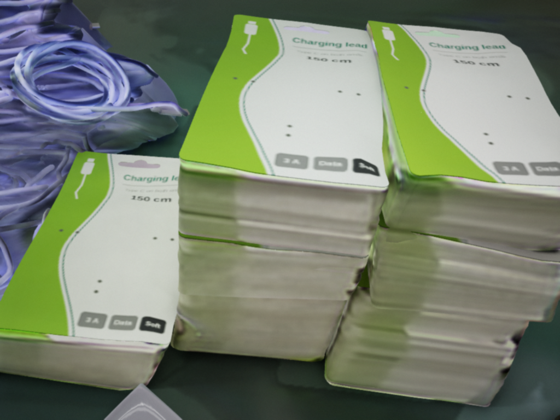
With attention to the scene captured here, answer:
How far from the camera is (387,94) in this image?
0.332m

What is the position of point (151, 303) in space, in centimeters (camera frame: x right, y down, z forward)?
(-7.7, 5.6, 35.0)

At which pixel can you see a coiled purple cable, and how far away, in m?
(72, 58), 0.453 m

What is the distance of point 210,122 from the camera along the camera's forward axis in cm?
30.1

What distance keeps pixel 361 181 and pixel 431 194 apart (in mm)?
37

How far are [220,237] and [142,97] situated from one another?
0.722 ft

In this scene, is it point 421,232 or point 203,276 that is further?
point 203,276

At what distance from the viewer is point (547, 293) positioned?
30.9 cm

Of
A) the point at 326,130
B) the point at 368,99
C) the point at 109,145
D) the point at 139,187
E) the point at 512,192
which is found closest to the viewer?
the point at 512,192

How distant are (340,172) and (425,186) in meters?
0.042

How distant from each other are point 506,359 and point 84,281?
0.258 metres

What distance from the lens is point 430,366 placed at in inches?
13.89

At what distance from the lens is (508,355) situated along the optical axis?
34.1 cm

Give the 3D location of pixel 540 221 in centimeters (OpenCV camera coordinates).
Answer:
(13.0, 0.6, 29.0)

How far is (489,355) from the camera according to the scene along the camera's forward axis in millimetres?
343

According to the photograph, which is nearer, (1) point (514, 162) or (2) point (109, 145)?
(1) point (514, 162)

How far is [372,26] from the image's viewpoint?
0.403m

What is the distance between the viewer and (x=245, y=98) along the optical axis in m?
0.324
